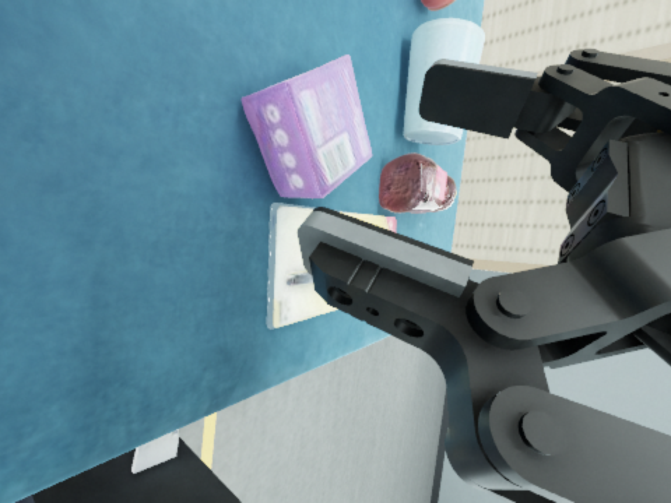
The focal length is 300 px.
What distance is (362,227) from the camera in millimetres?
66

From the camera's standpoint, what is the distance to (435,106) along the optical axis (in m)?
0.126

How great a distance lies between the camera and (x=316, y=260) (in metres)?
0.065

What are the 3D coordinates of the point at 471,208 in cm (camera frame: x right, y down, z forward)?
(36.0, -11.3, 80.8)

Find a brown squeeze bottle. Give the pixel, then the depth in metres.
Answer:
[403, 193], 0.318 metres

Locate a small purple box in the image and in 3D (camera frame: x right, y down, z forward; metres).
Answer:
[319,146], at (-0.010, -0.065, 0.188)

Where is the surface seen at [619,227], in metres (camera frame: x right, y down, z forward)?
(0.061, -0.005, 0.066)

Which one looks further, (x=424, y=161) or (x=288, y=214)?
(x=424, y=161)

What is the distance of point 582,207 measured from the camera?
0.285 feet

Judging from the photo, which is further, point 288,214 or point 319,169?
point 288,214

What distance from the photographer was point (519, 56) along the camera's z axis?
0.762 metres

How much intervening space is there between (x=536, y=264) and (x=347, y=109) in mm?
691

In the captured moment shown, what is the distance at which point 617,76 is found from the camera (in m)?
0.107

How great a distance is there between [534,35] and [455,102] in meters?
0.884

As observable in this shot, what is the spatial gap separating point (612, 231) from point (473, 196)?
0.815 metres

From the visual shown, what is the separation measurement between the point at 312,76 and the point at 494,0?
0.914 m

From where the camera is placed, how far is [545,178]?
0.717 m

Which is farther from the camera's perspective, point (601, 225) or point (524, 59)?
point (524, 59)

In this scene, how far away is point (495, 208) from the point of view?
77.4 cm
